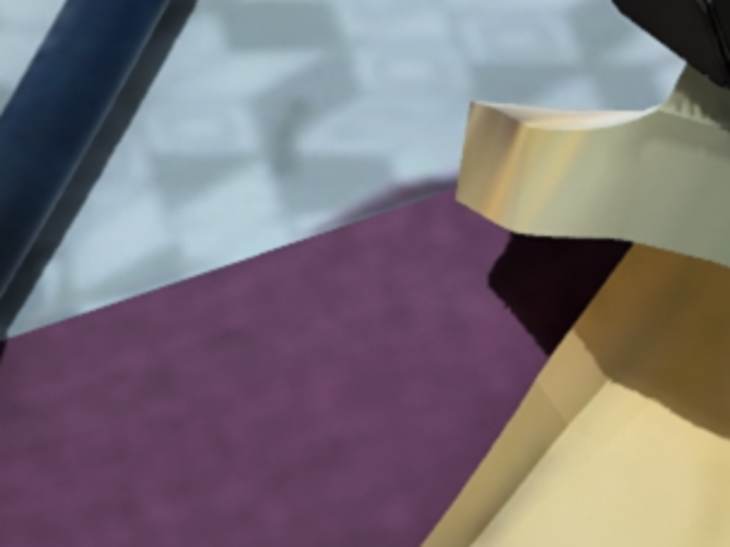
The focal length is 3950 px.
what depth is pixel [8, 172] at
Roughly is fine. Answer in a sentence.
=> That's 0.62 m.
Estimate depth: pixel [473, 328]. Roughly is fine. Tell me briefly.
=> Close to 0.60 m.
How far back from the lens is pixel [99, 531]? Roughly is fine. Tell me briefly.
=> Depth: 0.58 m.
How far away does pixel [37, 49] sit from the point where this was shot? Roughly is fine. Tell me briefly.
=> 0.64 m from the camera.
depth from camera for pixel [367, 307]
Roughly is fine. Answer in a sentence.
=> It's 0.61 m away.
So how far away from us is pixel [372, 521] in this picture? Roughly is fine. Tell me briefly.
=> Roughly 0.58 m.
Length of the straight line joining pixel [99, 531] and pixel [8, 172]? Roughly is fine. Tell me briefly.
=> Around 0.07 m.
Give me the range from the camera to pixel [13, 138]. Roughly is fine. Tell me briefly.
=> 0.62 m or so.
